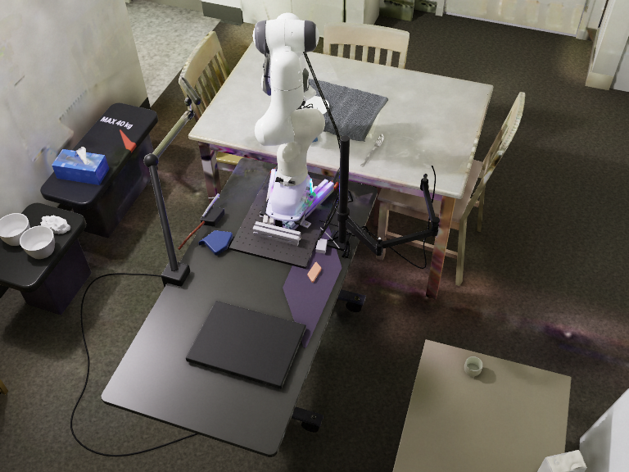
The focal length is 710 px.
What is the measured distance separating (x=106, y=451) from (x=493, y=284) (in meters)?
1.927

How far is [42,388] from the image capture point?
3.145 meters

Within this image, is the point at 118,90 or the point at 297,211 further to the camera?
the point at 118,90

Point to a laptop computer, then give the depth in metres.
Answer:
(237, 329), 2.429 metres

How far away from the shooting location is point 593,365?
316.9 centimetres

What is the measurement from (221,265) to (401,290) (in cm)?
113.3

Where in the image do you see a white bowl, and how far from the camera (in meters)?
(39, 236), 3.145 meters

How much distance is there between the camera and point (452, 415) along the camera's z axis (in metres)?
2.535

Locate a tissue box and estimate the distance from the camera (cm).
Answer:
(65,169), 336.4 cm

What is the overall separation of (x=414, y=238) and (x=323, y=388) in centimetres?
97.6

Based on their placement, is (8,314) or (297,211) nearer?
(297,211)

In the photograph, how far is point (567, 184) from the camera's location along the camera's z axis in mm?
3915

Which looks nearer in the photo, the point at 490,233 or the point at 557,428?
the point at 557,428

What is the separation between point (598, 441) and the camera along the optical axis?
272.2 cm

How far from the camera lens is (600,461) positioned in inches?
103.48

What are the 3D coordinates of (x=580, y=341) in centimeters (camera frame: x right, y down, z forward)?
(121.6, 48.1, 325.4)

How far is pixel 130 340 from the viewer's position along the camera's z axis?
330.0cm

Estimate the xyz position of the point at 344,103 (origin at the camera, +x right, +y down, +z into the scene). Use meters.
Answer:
(0.135, -0.598, 3.213)

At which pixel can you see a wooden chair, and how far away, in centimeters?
(518, 109), 296.4 centimeters

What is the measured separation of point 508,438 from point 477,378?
249 millimetres

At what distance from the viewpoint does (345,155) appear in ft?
7.719
